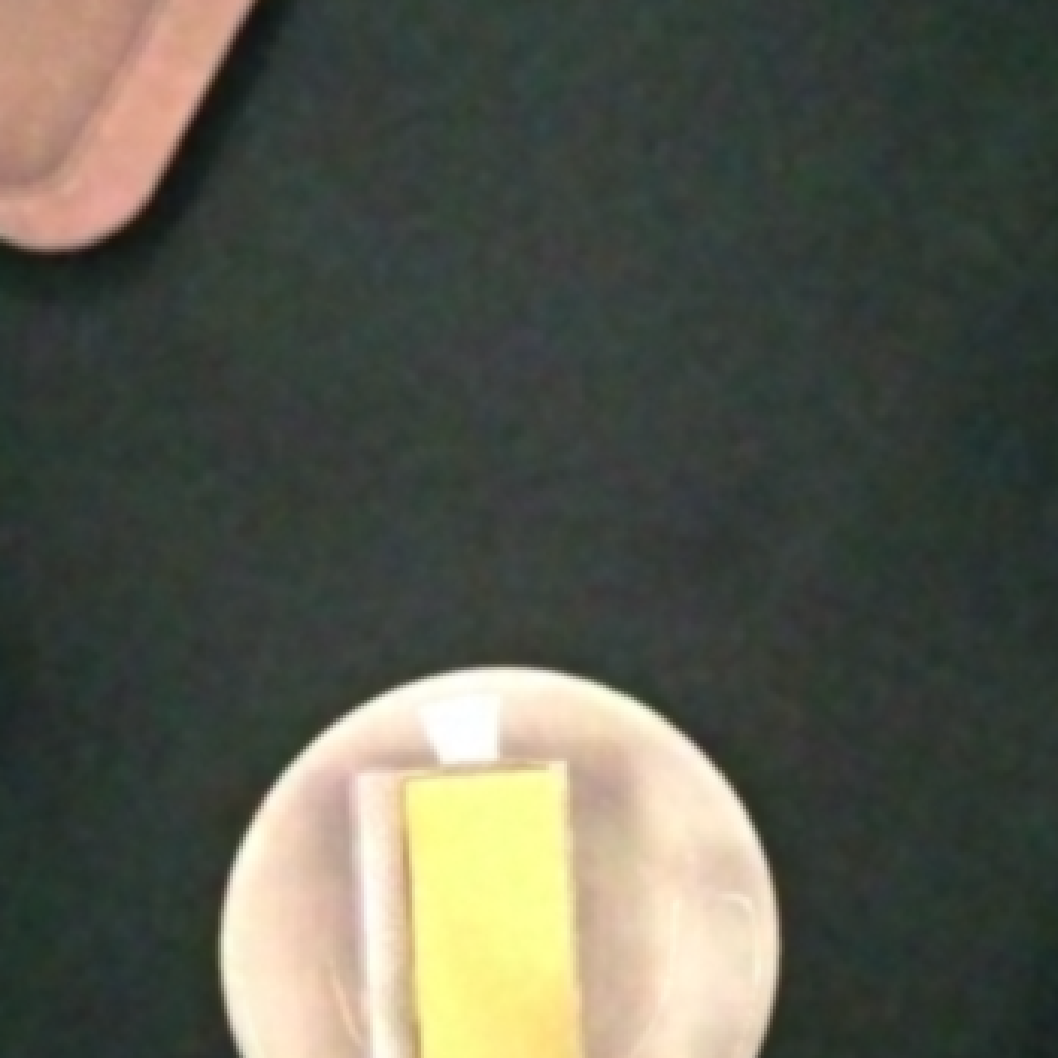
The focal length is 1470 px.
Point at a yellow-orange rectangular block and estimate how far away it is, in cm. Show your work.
Pixel: (495, 880)
Edges: (412, 1022), (575, 1012)
Apparent size = sqrt((575 - 412)**2 + (1022 - 1012)**2) = 163 px
True size ~ 2.5 cm
Depth = focal length * true size / apparent size = 1470 * 2.5 / 163 = 22.5 cm
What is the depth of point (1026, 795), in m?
0.274
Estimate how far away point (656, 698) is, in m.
0.270
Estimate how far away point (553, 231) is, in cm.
26.9
